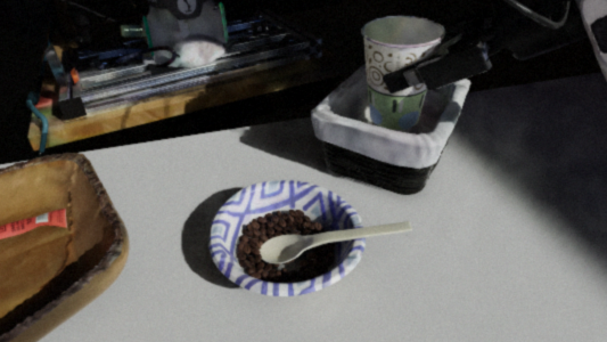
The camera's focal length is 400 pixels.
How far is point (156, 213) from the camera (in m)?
0.477
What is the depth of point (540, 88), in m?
0.668
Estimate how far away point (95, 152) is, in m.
0.606
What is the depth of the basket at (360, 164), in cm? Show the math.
Physical span ≈ 12.3 cm
Edges: (325, 162), (429, 176)
Span in pixels = sqrt((429 - 325)^2 + (176 - 162)^2) = 105 px
Depth = focal length * physical span / span in pixels = 400 * 12.3 / 105 = 46.9 cm
